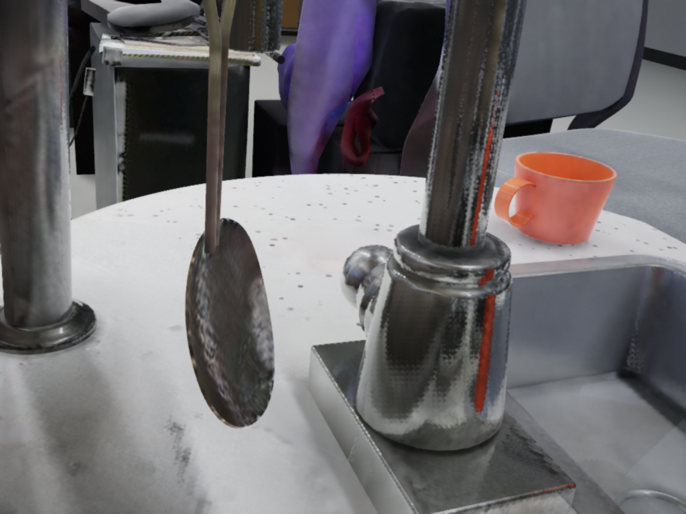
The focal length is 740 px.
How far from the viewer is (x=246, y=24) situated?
226mm

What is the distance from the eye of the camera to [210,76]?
0.122 metres

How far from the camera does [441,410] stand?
212mm

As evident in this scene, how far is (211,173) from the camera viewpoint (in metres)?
0.130

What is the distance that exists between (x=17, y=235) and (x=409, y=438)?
0.520 ft

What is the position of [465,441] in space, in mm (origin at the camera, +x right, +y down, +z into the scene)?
(36, 54, 217)

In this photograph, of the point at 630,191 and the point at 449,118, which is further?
the point at 630,191

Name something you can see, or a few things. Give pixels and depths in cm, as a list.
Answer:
- orange cup (557, 200): 41.2 cm
- hanging ladle (220, 296): 14.6 cm
- faucet (467, 94): 18.9 cm

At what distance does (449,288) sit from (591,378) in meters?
0.250

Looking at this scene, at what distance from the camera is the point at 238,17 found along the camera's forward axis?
226 millimetres

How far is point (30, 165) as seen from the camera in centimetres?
25.7

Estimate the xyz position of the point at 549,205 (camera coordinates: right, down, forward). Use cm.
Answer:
(11.6, -2.9, 41.5)

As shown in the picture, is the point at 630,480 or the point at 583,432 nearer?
the point at 630,480

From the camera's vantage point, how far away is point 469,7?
181mm

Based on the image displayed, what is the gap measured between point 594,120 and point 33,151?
108.3 cm

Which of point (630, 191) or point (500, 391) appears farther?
point (630, 191)

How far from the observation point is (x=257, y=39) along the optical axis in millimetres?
229

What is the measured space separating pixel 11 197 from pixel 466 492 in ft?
0.603
